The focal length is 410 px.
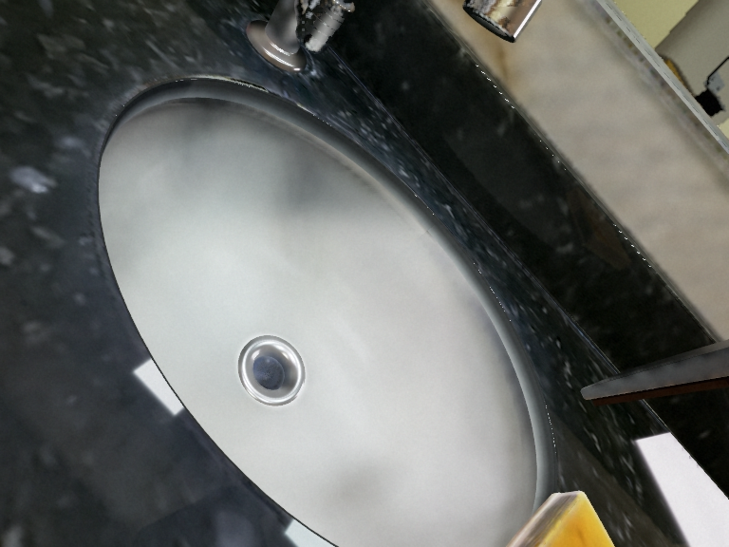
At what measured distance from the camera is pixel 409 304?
0.381 metres

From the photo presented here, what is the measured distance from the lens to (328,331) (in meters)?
0.375

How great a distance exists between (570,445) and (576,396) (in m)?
0.052

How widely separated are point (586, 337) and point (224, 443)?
13.17 inches

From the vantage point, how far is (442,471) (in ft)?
1.051

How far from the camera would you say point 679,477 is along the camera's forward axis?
367 millimetres

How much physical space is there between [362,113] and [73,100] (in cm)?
21.9

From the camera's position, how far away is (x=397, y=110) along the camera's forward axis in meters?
0.380

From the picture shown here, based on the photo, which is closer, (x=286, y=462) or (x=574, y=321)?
(x=286, y=462)

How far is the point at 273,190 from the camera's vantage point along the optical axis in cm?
35.2

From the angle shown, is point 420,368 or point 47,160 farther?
point 420,368

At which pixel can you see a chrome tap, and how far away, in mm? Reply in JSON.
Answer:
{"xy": [288, 31], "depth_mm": 301}

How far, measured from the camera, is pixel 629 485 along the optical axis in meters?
0.309

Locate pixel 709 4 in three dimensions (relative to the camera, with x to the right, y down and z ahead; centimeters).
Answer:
(22.5, -17.6, 27.1)

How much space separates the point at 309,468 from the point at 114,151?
242 millimetres

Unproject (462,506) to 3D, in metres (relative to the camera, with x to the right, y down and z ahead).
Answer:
(0.069, 0.164, 0.293)

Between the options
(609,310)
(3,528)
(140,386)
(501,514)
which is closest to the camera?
(3,528)

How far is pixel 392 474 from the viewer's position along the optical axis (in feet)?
1.048
